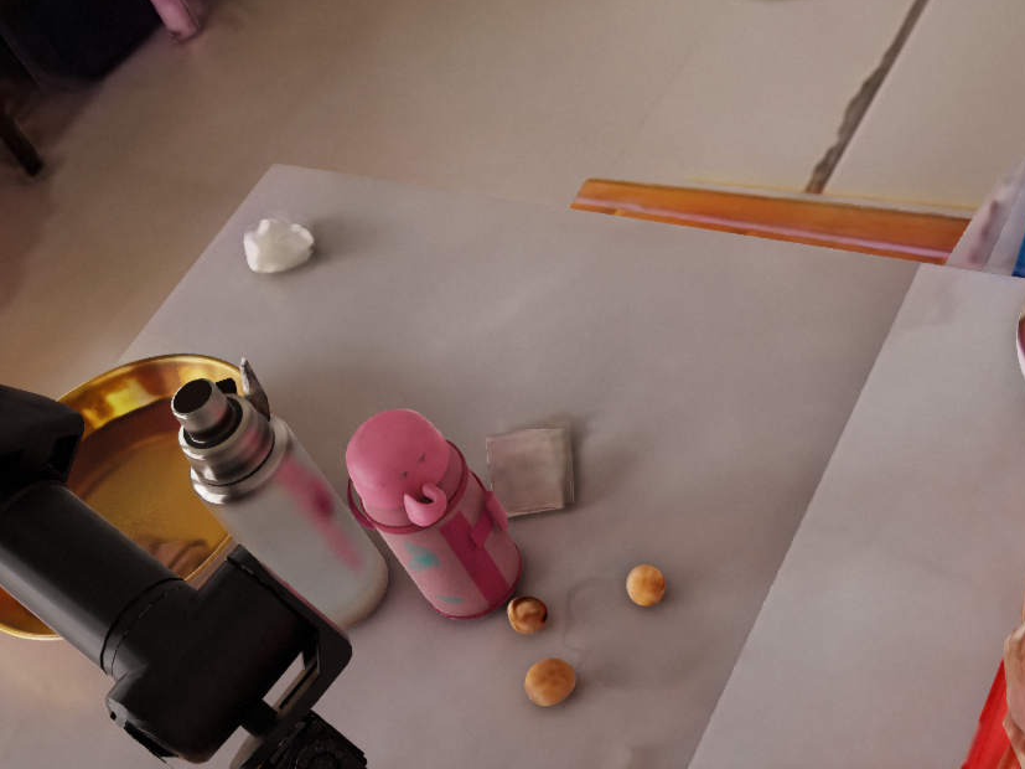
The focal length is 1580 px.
**Question:** Between the flat square packet @ (517,480) and the crumpled white tissue @ (277,249), which is further from where the shot was taken?
**Answer:** the crumpled white tissue

**Question:** With the gripper opened to 0.1 metres, will the crumpled white tissue @ (277,249) fit between the fingers? Return a boolean.
**Answer:** true

**Question:** Find the distance between the pink water bottle @ (475,572) and the camera.
**Answer:** around 1.3 metres

